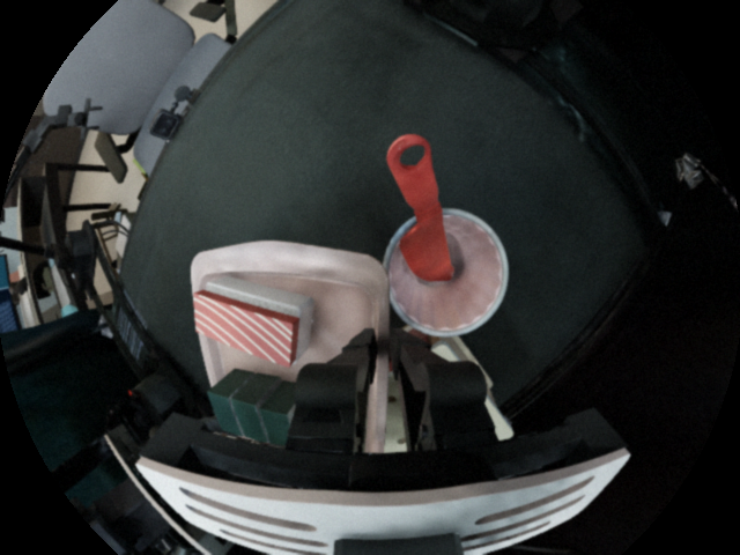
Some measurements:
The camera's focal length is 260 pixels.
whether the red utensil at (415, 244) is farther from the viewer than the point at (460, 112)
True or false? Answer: False.
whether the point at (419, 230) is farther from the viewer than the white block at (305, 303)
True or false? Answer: True.
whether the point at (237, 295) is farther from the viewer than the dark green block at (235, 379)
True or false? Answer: False.
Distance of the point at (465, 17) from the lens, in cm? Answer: 19.4 centimetres.
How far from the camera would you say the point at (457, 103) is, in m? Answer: 0.256 metres.
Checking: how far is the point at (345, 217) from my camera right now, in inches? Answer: 12.2 inches.
